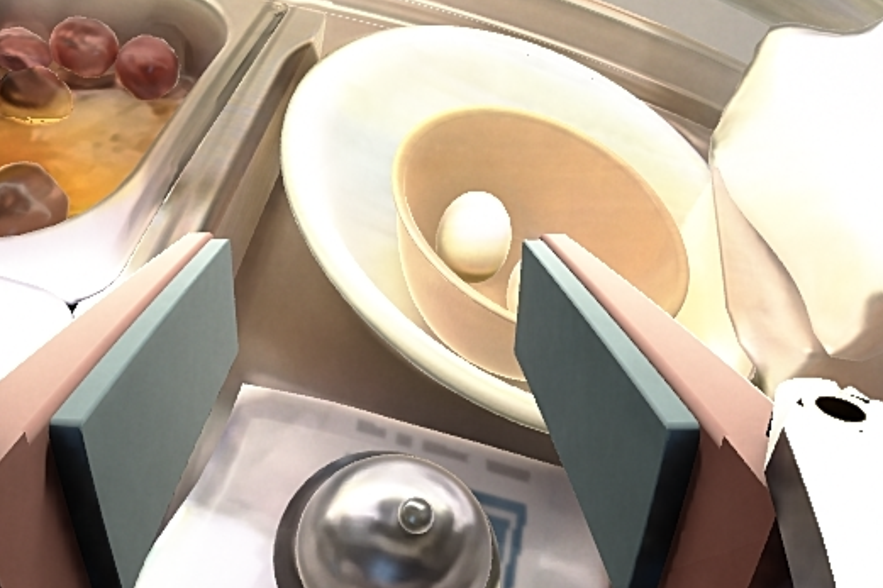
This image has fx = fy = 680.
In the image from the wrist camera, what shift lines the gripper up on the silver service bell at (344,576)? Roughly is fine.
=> Left: 0.01 m; down: 0.11 m
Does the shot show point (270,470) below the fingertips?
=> Yes
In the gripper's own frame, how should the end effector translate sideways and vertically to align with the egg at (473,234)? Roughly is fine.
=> Right: 0.05 m; down: 0.04 m
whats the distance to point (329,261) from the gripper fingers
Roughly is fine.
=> 0.14 m
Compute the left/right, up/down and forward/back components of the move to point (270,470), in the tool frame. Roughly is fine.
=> Left: 0.04 m; down: 0.11 m; forward: 0.11 m
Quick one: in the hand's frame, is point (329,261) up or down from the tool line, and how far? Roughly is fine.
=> Down: 0.03 m
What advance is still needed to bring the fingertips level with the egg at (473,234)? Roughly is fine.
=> 0.21 m
